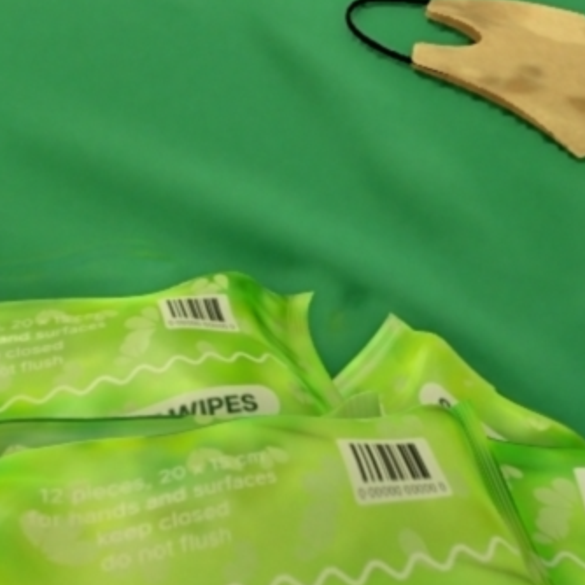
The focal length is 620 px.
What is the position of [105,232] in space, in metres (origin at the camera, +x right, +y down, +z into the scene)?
(-0.068, -0.021, 0.241)

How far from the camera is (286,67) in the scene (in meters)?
0.305

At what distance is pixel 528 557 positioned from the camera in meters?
0.140

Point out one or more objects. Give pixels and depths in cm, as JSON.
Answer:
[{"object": "tan mask", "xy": [545, 86], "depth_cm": 30.6}]

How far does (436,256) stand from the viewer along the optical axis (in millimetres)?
248

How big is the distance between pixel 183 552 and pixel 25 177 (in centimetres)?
18.8

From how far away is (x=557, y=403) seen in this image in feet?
0.704

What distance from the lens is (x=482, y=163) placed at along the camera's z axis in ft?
0.923

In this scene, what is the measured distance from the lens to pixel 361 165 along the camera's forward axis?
27.3 centimetres

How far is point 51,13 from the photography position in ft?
1.018

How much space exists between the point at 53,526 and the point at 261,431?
4.4cm

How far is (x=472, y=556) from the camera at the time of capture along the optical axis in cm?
12.0

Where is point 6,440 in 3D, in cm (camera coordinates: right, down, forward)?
(-6.6, 3.6, 15.0)
